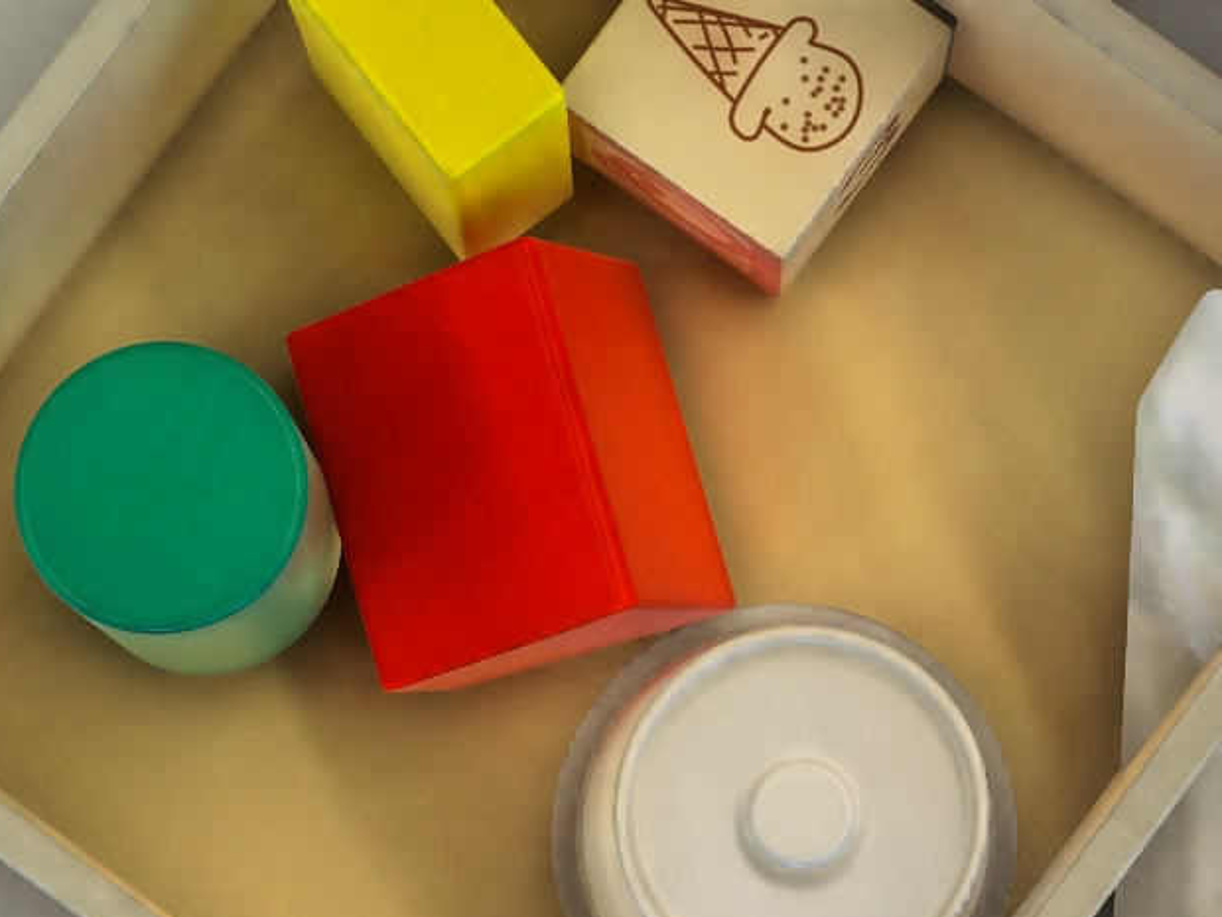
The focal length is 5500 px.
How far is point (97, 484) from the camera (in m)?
0.53
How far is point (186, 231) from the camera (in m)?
0.60
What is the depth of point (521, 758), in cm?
59.0
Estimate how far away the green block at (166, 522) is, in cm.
53.1
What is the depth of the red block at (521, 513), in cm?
58.0
